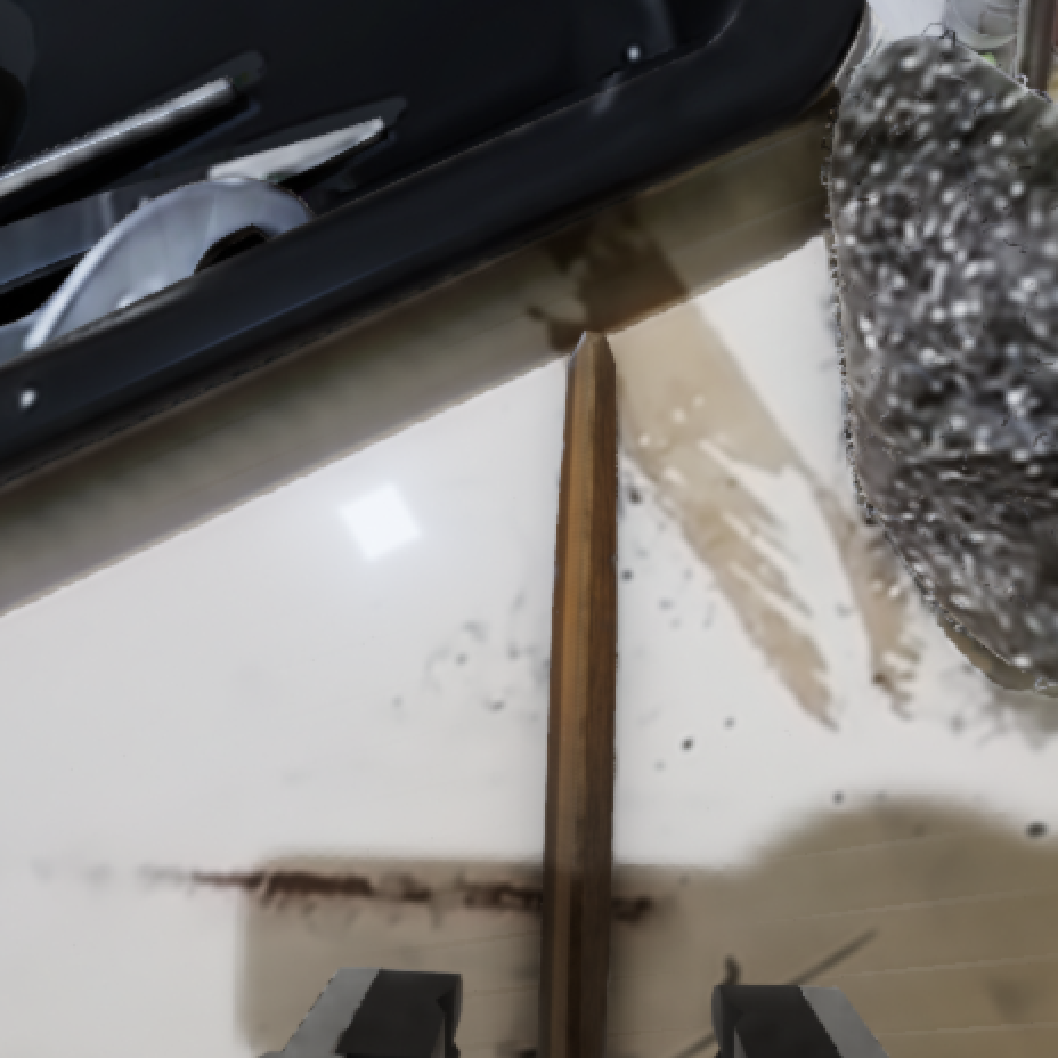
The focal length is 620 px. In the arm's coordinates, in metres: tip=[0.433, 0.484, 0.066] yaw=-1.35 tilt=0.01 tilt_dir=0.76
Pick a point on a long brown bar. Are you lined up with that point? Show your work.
Long brown bar: pixel (589, 678)
Going straight down, the gripper lands at: (583, 893)
Gap right in the image ≈ 0.001 m
Gap up in the image ≈ 0.039 m
Image right, in the arm's axes = (cos(yaw), sin(yaw)) = (cos(-1.35), sin(-1.35)) = (0.219, -0.976)
Image up, in the arm's axes = (-sin(yaw), cos(yaw)) = (0.976, 0.219)
Move = gap right * image right + gap up * image up = 0.001 * (0.219, -0.976) + 0.039 * (0.976, 0.219) = (0.038, 0.008) m
Goal = tip + move = (0.433, 0.484) + (0.038, 0.008) = (0.471, 0.492) m
Length of the move = sqrt(0.038^2 + 0.008^2) = 0.039 m
Lined up (within 0.02 m)? 0.039 >= 0.02, so no
